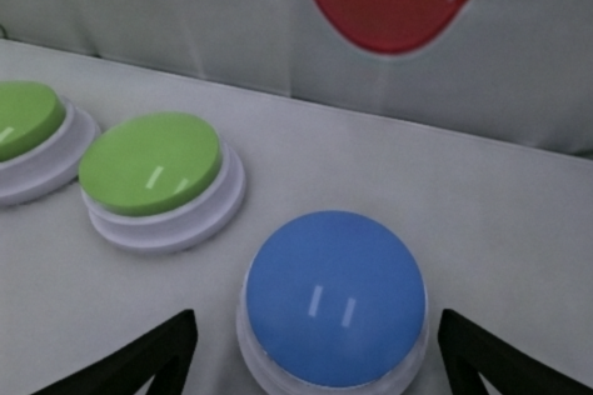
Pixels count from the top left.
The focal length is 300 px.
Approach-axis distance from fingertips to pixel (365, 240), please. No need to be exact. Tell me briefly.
Close to 2 cm.
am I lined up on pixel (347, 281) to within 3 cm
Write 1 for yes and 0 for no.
1
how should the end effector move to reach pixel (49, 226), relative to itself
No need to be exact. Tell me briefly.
15 cm to the left, 0 cm up and 7 cm forward.
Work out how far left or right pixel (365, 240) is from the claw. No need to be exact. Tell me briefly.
2 cm to the right to line up with pixel (365, 240).
